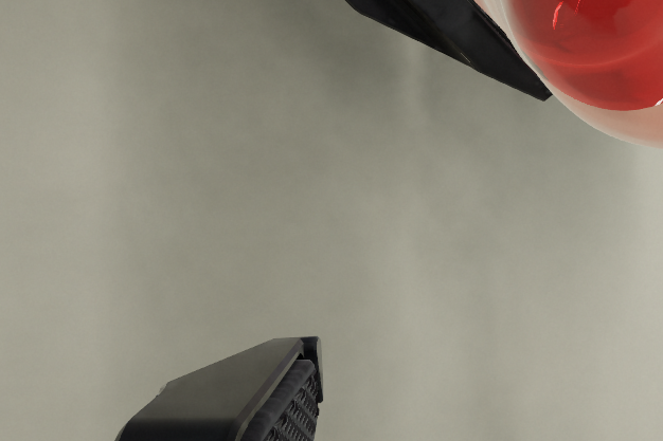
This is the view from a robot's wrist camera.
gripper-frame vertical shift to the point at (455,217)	78mm down.
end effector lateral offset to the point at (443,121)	16mm left.
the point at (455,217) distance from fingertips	193mm.
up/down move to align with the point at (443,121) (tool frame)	58mm down.
